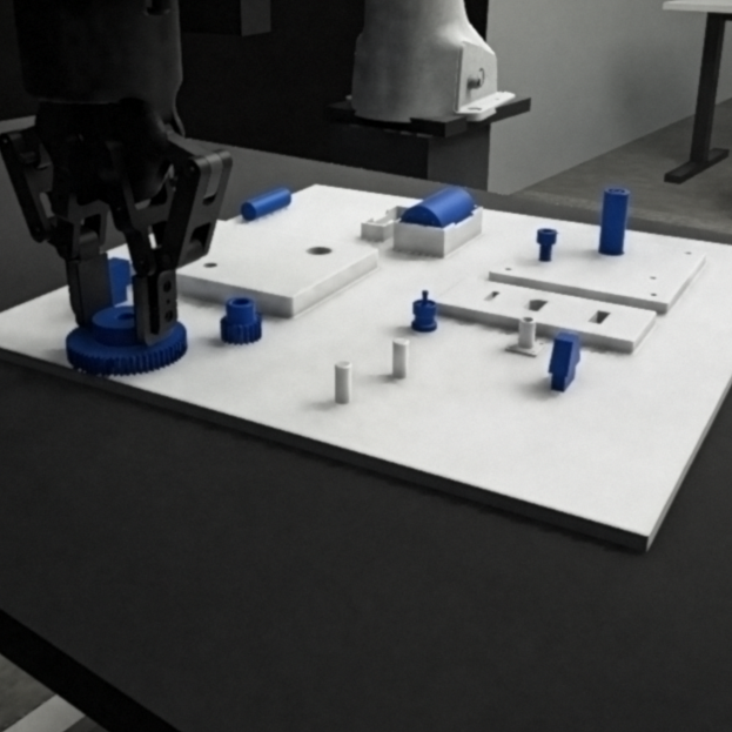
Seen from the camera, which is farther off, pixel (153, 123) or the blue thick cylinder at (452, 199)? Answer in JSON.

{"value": "blue thick cylinder at (452, 199)"}

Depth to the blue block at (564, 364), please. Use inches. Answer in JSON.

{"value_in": 18.9}

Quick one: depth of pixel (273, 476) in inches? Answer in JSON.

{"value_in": 16.8}

